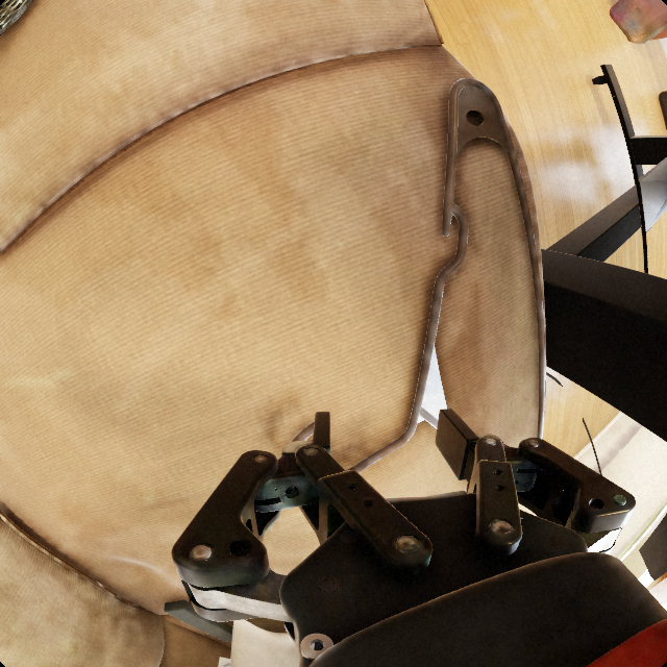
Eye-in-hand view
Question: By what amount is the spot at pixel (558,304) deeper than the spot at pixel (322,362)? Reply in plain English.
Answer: 5.1 cm more distance.

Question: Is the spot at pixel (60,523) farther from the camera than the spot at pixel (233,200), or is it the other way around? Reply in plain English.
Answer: That would be the spot at pixel (60,523).

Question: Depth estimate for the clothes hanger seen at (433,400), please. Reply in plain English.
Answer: Roughly 22.7 cm from the viewpoint.

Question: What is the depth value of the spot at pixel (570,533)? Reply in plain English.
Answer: 6.1 cm from the camera.

